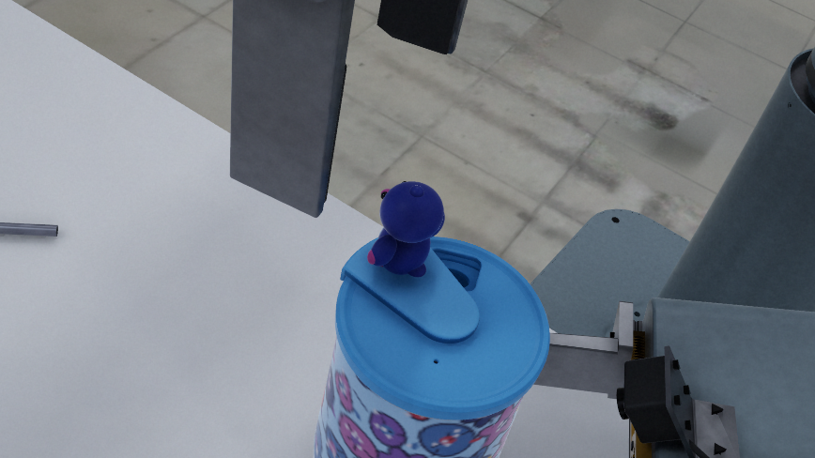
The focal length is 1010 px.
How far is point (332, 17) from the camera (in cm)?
24.0
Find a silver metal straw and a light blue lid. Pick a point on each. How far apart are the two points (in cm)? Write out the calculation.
Silver metal straw: pixel (48, 231), depth ≈ 51.9 cm
Light blue lid: pixel (405, 343), depth ≈ 35.6 cm
Offset in the image plane ≈ 18.9 cm
Depth offset = 51.9 − 35.6 = 16.3 cm
Total distance = √(offset in the image plane² + depth offset²) = √(18.9² + 16.3²) = 25.0 cm
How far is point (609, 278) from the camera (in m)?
1.476
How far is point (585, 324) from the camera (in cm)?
140.6
